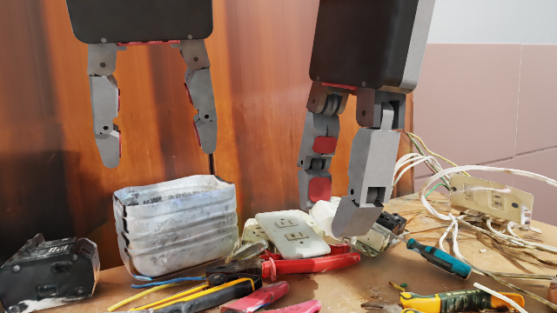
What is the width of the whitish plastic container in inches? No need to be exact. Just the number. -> 6
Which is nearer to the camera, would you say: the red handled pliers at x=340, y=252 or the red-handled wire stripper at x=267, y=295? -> red-handled wire stripper
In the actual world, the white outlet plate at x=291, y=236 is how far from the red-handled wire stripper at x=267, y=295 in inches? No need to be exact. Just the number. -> 5
